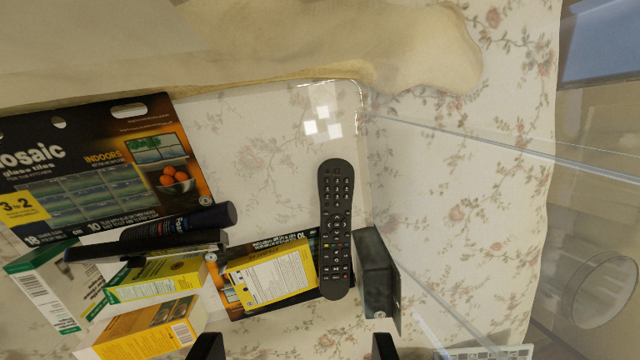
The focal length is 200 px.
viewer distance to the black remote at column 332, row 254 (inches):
10.4
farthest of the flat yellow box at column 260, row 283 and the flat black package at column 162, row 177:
flat yellow box
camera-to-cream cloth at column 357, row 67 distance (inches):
8.4
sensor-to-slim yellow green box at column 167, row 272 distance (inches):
9.5
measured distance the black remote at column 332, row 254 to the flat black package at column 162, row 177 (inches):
8.8
